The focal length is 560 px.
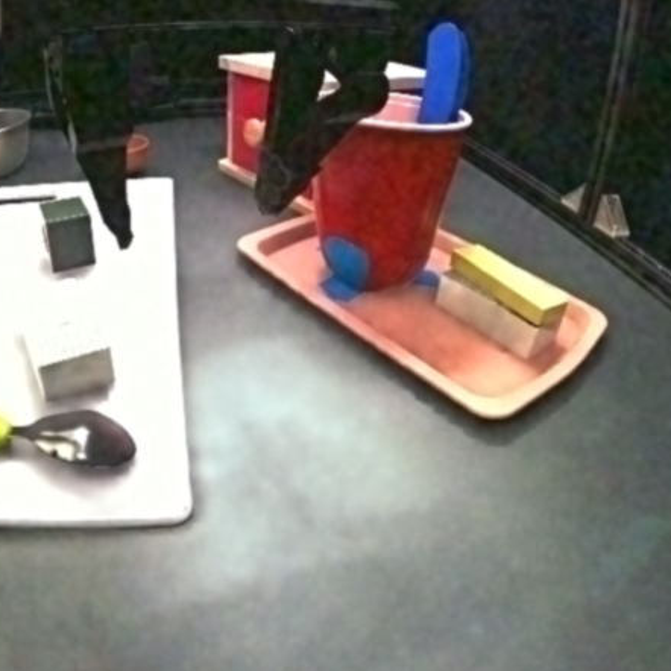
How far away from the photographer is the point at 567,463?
0.241 metres

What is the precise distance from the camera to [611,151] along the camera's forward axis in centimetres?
40.0

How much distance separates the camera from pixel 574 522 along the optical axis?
213mm

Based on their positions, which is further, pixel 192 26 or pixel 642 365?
pixel 642 365

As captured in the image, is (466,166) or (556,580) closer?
(556,580)

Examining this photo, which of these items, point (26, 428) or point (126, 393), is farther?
point (126, 393)

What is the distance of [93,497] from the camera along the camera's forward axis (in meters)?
0.194

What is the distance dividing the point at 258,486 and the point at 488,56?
56.0 cm

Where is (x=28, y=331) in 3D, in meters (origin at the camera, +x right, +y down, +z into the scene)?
(-0.145, 0.001, 0.235)

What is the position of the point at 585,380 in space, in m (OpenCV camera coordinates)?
(0.141, 0.028, 0.293)

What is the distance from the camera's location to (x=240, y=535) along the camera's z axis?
19.8 centimetres

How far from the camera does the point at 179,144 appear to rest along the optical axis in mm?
572

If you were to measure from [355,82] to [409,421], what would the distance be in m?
0.153

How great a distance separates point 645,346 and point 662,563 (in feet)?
0.560

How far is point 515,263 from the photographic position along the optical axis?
0.404 metres

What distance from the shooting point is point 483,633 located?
0.562ft

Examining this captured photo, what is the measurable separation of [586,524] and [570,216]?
329 millimetres
